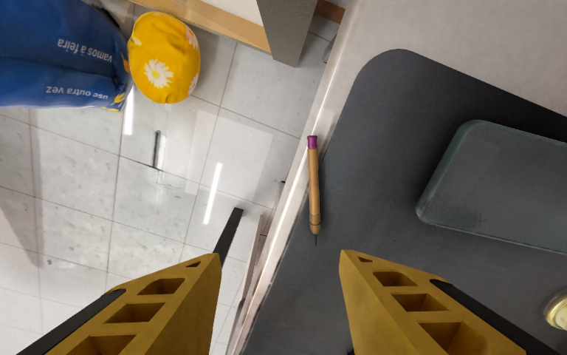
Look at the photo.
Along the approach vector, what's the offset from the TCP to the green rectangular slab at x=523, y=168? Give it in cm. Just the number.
5.5
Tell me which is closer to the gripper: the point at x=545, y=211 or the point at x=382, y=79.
point at x=382, y=79
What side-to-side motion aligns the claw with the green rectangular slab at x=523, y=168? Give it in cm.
16.7 to the right
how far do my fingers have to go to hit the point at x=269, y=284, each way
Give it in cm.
1.1 to the left, then 11.3 down, then 7.4 forward
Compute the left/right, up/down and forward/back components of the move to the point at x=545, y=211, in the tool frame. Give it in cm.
19.8 to the right, then 1.2 down, then 5.2 forward
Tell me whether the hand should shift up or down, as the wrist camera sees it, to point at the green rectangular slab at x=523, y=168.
up
